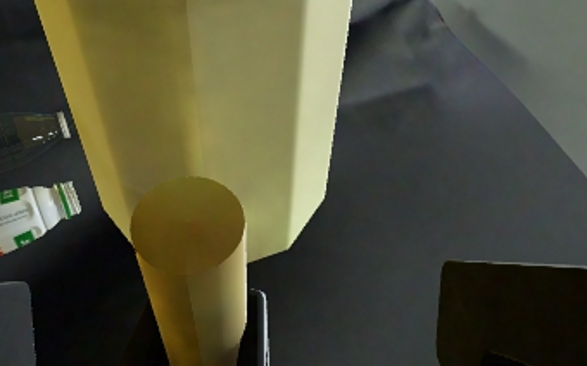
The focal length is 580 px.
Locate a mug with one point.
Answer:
(218,140)

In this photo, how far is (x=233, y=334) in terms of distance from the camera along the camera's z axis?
137 millimetres

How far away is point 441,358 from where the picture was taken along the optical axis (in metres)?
0.084

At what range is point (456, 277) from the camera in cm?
7.8

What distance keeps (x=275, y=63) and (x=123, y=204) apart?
7.2cm

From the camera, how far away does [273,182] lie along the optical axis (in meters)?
0.165

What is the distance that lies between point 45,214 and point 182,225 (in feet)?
1.701

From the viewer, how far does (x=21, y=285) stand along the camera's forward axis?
75 mm

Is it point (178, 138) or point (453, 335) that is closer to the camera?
point (453, 335)

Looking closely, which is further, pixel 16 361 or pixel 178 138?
pixel 178 138

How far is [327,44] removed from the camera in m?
0.144

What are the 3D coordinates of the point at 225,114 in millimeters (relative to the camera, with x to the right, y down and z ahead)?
(-17, -17, 137)

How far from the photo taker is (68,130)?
637 millimetres

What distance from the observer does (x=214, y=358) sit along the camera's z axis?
141 mm

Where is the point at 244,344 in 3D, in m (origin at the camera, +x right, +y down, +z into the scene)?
(-0.013, 0.039, 0.144)

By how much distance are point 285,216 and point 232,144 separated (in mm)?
43
